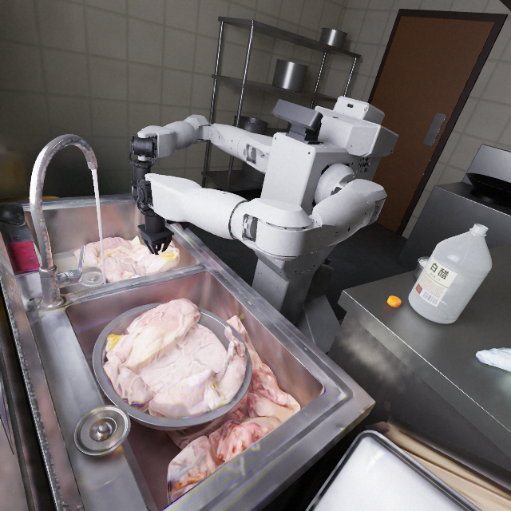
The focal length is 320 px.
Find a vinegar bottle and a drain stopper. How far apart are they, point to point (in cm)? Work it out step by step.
Vinegar bottle: at (435, 284), depth: about 97.4 cm
Drain stopper: at (95, 433), depth: about 53.9 cm
Difference in the image plane: about 83.5 cm
Depth difference = 97.4 - 53.9 = 43.5 cm
Straight-line distance = sqrt(difference in the image plane^2 + depth difference^2) = sqrt(83.5^2 + 43.5^2) = 94.2 cm
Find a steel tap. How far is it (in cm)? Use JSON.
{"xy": [49, 294], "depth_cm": 74.7}
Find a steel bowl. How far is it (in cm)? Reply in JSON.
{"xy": [210, 319], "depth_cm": 92.7}
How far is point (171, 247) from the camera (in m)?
1.033
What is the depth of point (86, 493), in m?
0.481
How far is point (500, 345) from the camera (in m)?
0.990
